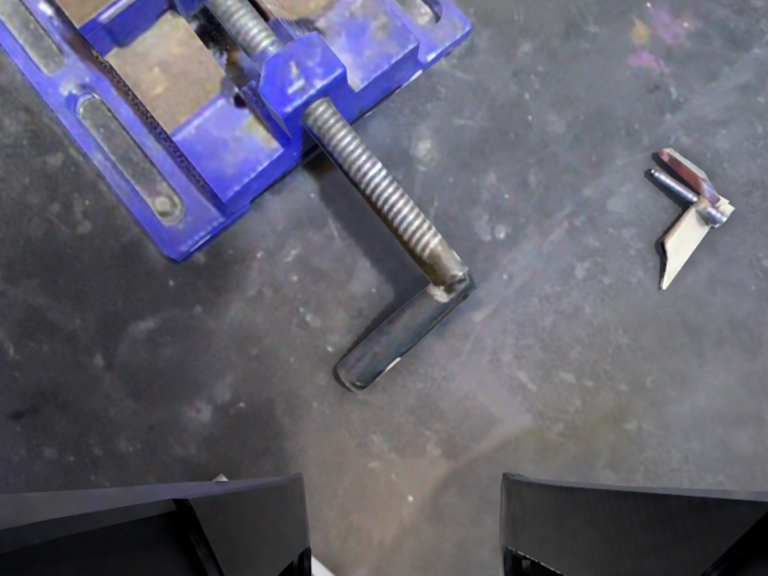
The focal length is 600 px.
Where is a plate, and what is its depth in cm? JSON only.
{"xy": [694, 179], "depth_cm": 24.3}
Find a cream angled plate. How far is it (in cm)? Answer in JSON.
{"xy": [678, 244], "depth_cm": 24.5}
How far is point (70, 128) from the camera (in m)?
0.26
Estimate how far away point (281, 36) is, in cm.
25.8
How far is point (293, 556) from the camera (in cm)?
6.7
